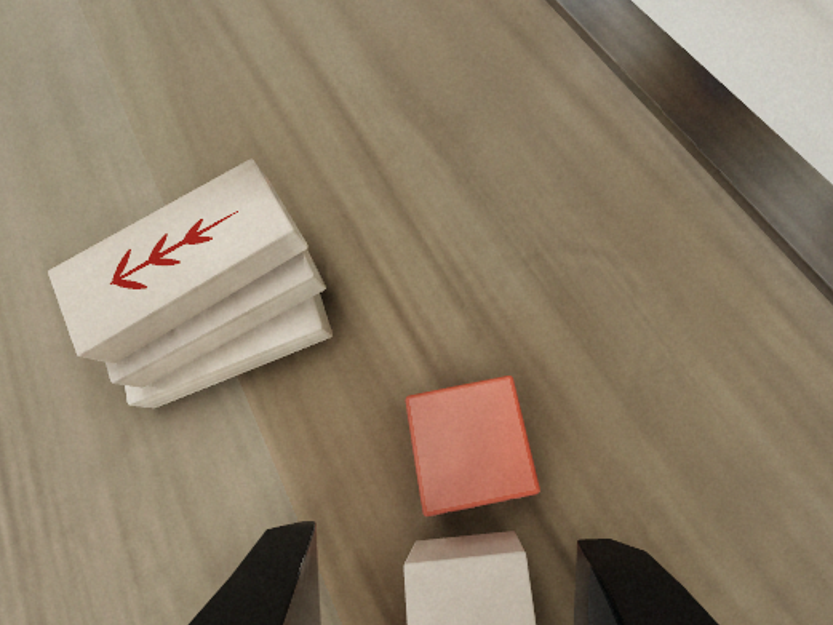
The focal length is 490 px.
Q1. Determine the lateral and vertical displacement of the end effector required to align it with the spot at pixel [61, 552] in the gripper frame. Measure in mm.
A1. The sideways and vertical offset from the gripper's axis to the spot at pixel [61, 552] is 113 millimetres left and 26 millimetres down.

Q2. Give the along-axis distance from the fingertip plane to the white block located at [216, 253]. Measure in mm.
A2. I'd say 34 millimetres.

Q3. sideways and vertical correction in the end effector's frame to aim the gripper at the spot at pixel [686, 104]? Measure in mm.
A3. The sideways and vertical offset from the gripper's axis to the spot at pixel [686, 104] is 90 millimetres right and 113 millimetres up.

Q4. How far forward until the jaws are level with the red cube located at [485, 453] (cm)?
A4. About 2.2 centimetres, forward only.

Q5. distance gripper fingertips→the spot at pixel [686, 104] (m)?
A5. Looks like 0.171 metres.

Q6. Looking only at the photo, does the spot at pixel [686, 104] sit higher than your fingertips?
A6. Yes.

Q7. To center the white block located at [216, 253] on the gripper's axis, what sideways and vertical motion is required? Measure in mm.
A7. Move the gripper 61 millimetres left and 63 millimetres up.

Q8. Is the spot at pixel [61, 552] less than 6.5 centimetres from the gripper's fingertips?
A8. No.

